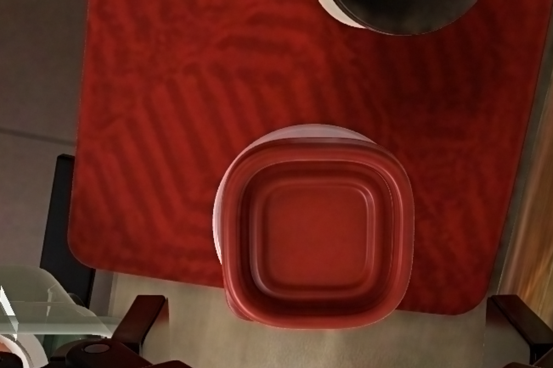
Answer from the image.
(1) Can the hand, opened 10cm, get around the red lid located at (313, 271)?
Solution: yes
